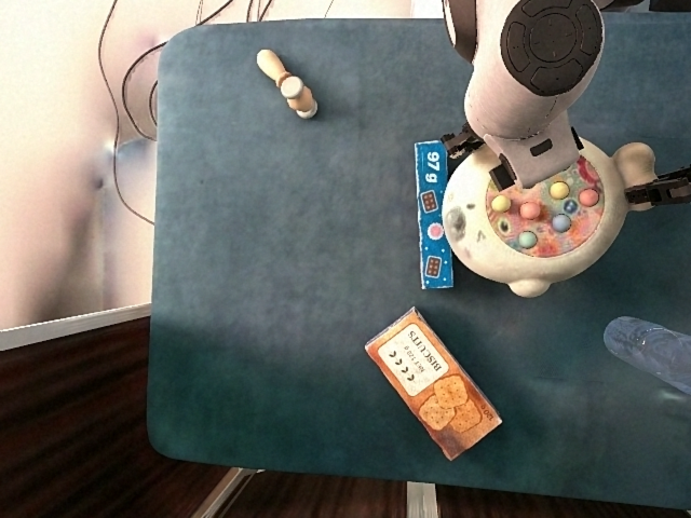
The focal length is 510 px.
Prompt: What's the depth to the clear water bottle at column 673, row 364? (in centimeters) Roughly is fine. Leave out the unit.
Response: 55

Prompt: Say the depth of the wooden mallet at column 266, row 58. (in centimeters) Roughly is fine. Leave out the unit.
Response: 78

Prompt: Report the depth value at the point at column 539, row 58. (in centimeters) Roughly is fine. Leave out the unit.
Response: 36

Prompt: Depth reading at the point at column 351, row 207? (in centimeters) Roughly is fine. Leave out the unit.
Response: 80

Prompt: Need to know how much deeper the point at column 599, row 314 is than the point at column 528, row 250. (in centimeters) Roughly is fine. Leave out the unit.
Response: 11

Prompt: how far apart the point at column 350, row 296 and the point at column 599, row 314
(in centimeters) Roughly is fine. Leave out the unit.
Response: 37

Prompt: Report the depth value at the point at column 350, row 296. (in centimeters) Roughly is fine. Leave out the unit.
Response: 81

